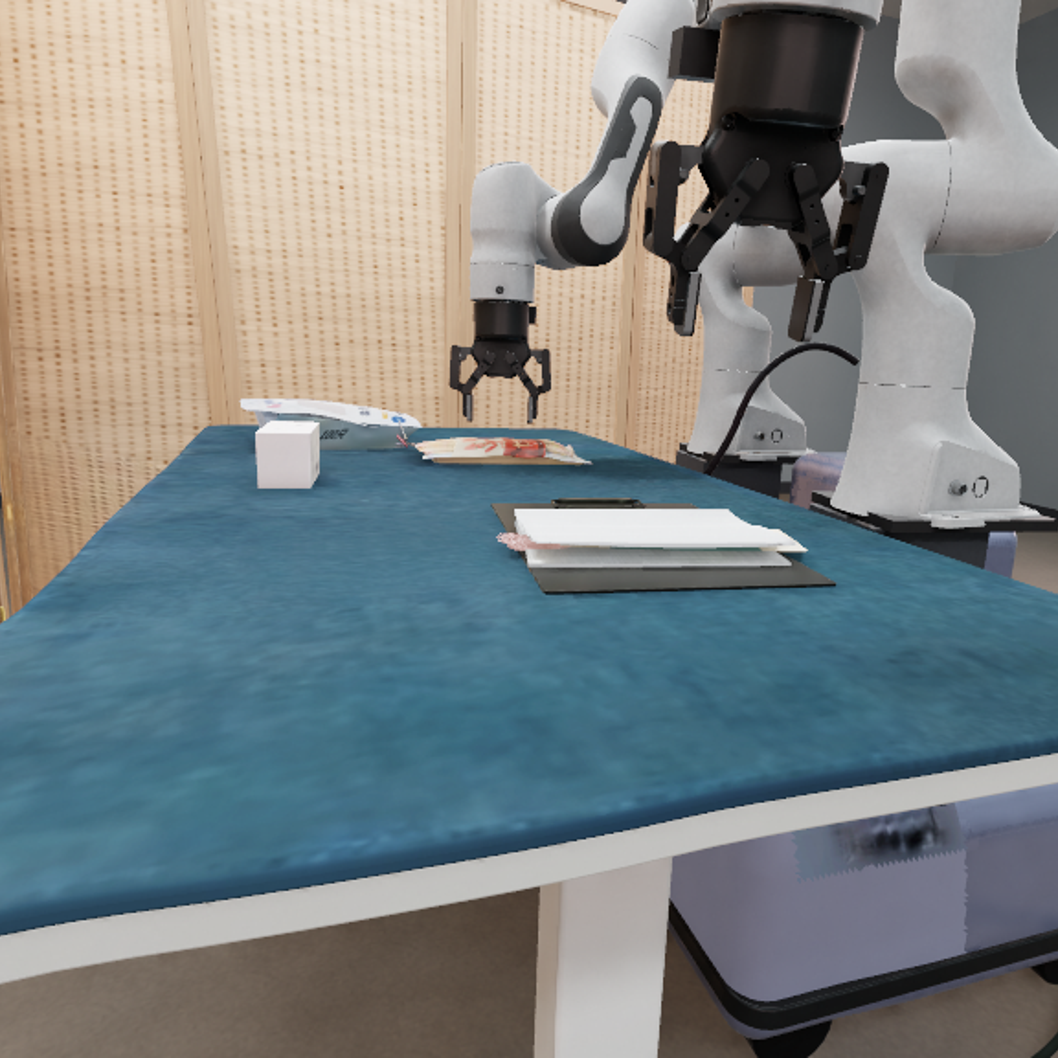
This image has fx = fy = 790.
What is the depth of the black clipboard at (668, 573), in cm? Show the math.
Real size ≈ 22.7 cm
Edges: (530, 573), (820, 573)
Size in pixels = 820 - 530 = 290 px
Distance = focal length · real size / size in pixels = 790 · 22.7 / 290 = 61.8 cm
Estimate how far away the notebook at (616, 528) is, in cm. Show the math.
Real size ≈ 21.7 cm
Edges: (516, 528), (765, 528)
Size in pixels = 765 - 516 = 249 px
Distance = focal length · real size / size in pixels = 790 · 21.7 / 249 = 68.8 cm
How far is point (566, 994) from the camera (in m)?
0.53
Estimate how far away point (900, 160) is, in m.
0.79
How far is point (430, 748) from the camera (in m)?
0.33
